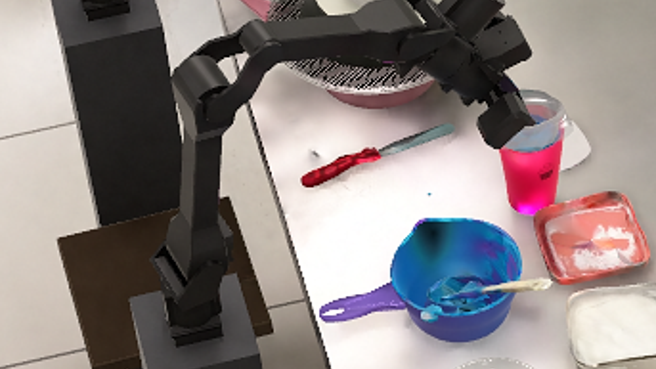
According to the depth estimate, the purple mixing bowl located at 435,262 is 3.60 metres from the camera.
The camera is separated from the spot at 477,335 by 3.52 metres.
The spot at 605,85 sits 3.83 metres from the camera.
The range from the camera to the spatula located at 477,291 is 3.51 metres.
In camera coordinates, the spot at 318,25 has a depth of 3.35 metres.
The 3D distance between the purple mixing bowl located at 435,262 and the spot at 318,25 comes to 0.41 metres.
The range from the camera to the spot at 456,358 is 3.53 metres.
